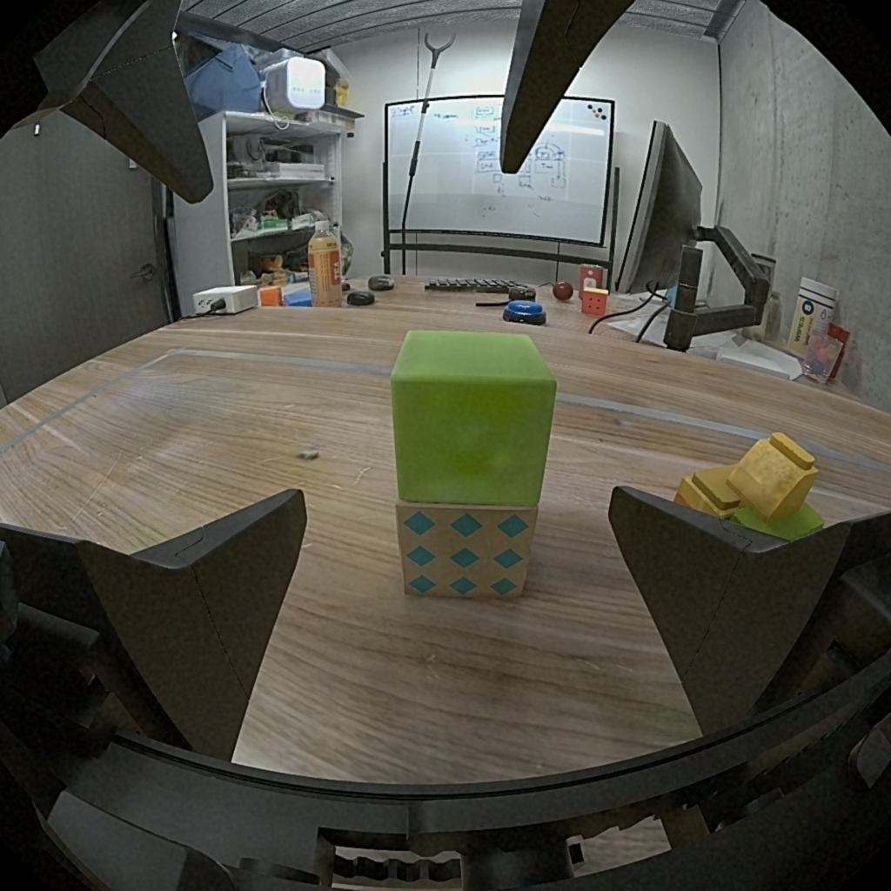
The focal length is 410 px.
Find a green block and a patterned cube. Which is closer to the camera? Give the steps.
Green block: at (466, 411), depth ≈ 13.3 cm
Patterned cube: at (474, 558), depth ≈ 16.7 cm
Compare the depths: 13.3 < 16.7
Closer: green block
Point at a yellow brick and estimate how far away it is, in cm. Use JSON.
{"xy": [768, 487], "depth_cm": 14.5}
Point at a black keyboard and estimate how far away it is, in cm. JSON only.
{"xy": [474, 284], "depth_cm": 103.4}
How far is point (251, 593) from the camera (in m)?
0.075
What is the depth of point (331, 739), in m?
0.120
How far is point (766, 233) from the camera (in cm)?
109.4
